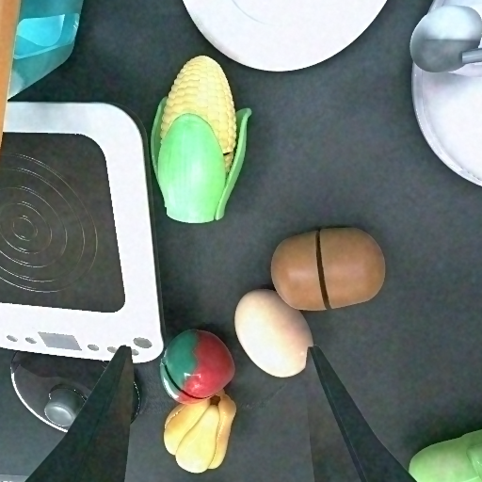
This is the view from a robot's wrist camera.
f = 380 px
**Question:** Am I supposed to move up or down in my camera frame to point at the toy corn cob located at (194, 176)?
**Answer:** It has to go up to point at the toy corn cob located at (194, 176).

**Question:** What about the brown toy vegetable located at (296, 255), within 200 millimeters of the jaw tips?
**Answer:** yes

**Question:** Quick sanity check: is the toy egg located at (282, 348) closer than 200 millimeters to the end effector tips?
**Answer:** yes

**Question:** distance left right from fingers to the toy corn cob located at (194, 176)?
**Answer:** 11 millimeters to the left, more or less.

